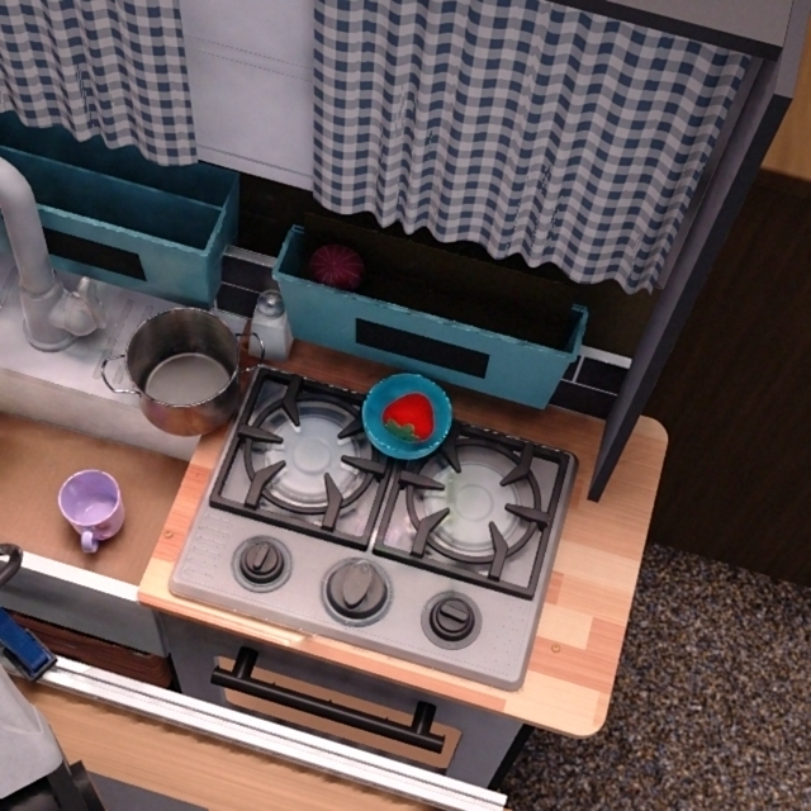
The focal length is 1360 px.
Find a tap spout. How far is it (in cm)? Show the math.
Position in the image: (27, 221)
Opposite edges: (7, 229), (40, 221)
Span in pixels = sqrt((40 - 7)**2 + (229 - 221)**2) = 34 px
Actual span ~ 2.5 cm
Depth = focal length * actual span / span in pixels = 1360 * 2.5 / 34 = 100.0 cm
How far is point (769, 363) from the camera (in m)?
1.304
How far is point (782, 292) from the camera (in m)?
1.203
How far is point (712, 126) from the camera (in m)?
0.835
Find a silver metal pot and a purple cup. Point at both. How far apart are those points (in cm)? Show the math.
Silver metal pot: at (170, 346), depth ~ 118.9 cm
Purple cup: at (96, 494), depth ~ 121.7 cm
Difference in the image plane ~ 14.9 cm
Depth difference = 121.7 - 118.9 = 2.8 cm
Straight-line distance = sqrt(difference in the image plane**2 + depth difference**2) = sqrt(14.9**2 + 2.8**2) = 15.2 cm
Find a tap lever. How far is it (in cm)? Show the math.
Position in the image: (77, 321)
Opposite edges: (72, 292), (91, 331)
Span in pixels = sqrt((91 - 72)**2 + (331 - 292)**2) = 43 px
Actual span ~ 3.7 cm
Depth = focal length * actual span / span in pixels = 1360 * 3.7 / 43 = 117.0 cm
